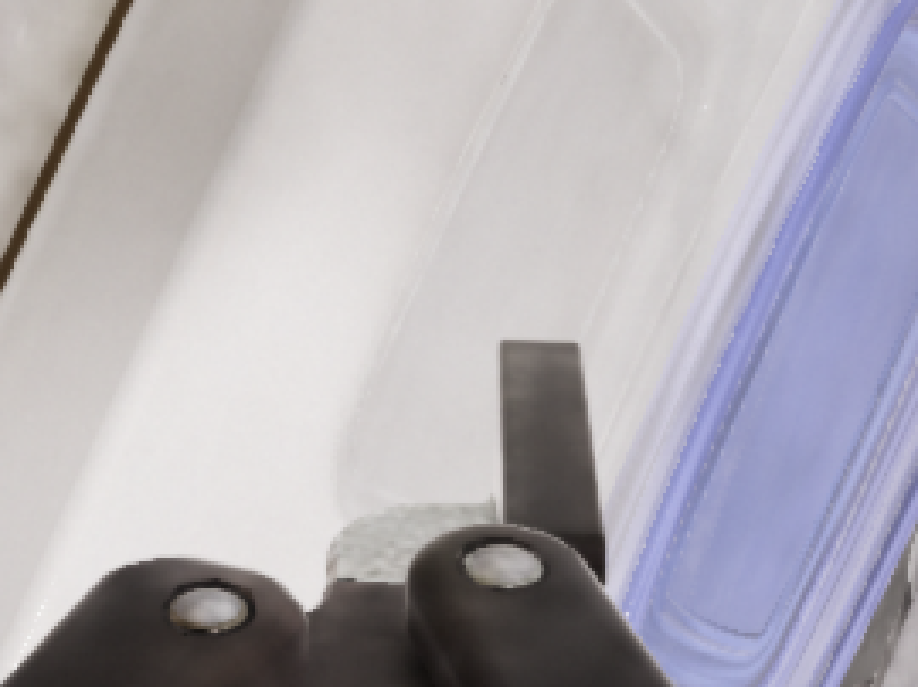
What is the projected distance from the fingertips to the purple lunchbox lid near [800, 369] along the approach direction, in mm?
156 mm
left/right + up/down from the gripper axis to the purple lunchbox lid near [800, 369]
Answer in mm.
30 mm to the right; 63 mm down
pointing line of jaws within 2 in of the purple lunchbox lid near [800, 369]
no
